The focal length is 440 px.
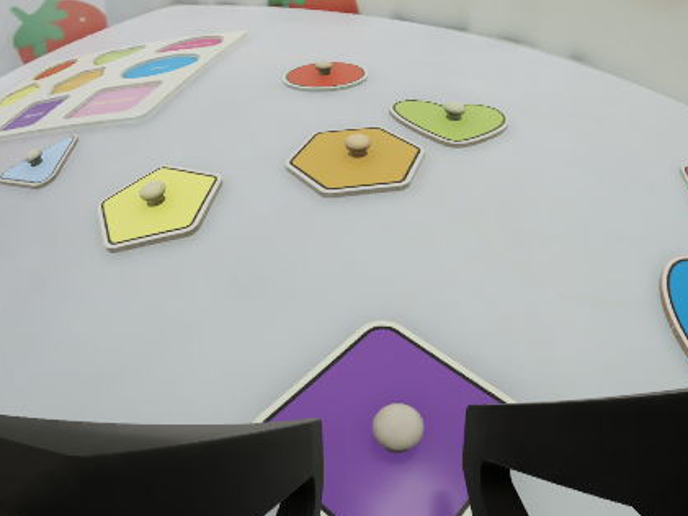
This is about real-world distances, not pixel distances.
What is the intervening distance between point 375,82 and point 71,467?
1.069ft

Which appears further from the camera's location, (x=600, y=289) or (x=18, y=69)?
(x=18, y=69)

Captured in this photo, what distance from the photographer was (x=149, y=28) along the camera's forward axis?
0.56m

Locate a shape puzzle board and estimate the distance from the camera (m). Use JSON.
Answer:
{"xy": [102, 98], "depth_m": 0.328}

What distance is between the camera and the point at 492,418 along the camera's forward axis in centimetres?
6.4

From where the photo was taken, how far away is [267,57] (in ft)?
1.21

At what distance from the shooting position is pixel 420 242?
0.17 m

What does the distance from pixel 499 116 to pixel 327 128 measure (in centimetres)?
10.8

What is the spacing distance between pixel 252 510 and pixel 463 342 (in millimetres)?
111

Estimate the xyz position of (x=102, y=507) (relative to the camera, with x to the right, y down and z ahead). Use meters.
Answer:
(-0.012, 0.012, 0.016)

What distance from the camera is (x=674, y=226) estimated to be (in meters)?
0.18

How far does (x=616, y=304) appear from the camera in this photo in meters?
0.14

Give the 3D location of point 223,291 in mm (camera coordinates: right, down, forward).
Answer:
(-45, 12, 158)

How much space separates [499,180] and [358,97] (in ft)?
0.42

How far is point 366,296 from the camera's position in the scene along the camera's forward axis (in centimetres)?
15.4

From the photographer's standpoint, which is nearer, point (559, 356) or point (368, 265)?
point (559, 356)

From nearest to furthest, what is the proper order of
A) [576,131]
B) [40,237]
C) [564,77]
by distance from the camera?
[40,237] < [576,131] < [564,77]

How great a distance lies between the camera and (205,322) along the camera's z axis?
14.8 centimetres
